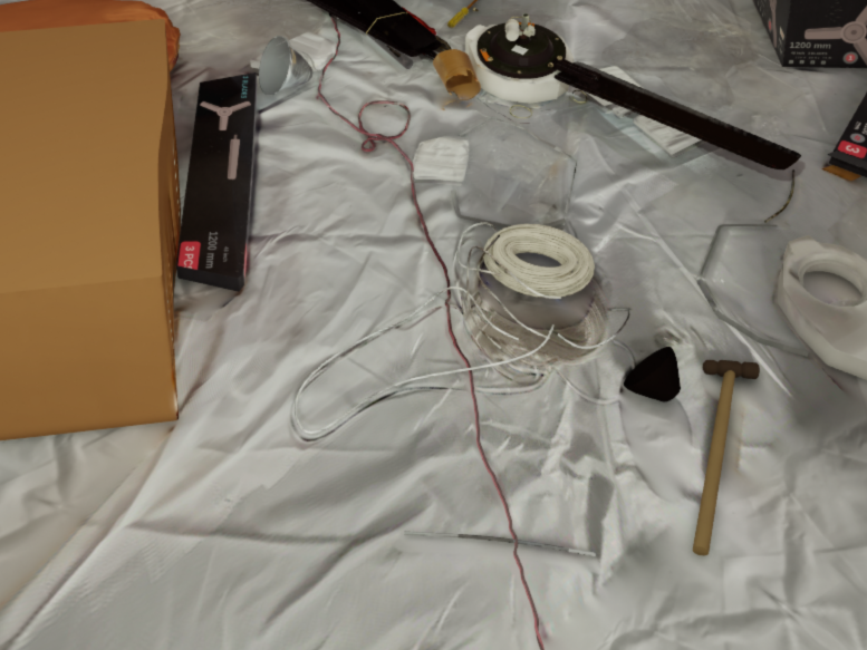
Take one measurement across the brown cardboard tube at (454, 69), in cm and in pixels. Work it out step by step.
Real size ~ 11.6 cm
Opposite edges: (445, 50), (470, 99)
Apparent size = sqrt((470 - 445)**2 + (99 - 50)**2) = 55 px
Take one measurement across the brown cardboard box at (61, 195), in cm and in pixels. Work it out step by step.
Real size ~ 72.0 cm
Opposite edges: (52, 27), (74, 432)
Apparent size = sqrt((74 - 52)**2 + (432 - 27)**2) = 406 px
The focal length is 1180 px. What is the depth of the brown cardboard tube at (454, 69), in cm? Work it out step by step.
Distance from the camera = focal length * real size / apparent size = 1180 * 11.6 / 55 = 248.9 cm
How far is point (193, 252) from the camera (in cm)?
214.0
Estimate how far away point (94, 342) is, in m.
1.773
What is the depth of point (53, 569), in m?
1.743
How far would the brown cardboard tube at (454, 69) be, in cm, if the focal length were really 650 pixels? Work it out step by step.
Distance from the camera = focal length * real size / apparent size = 650 * 11.6 / 55 = 137.1 cm
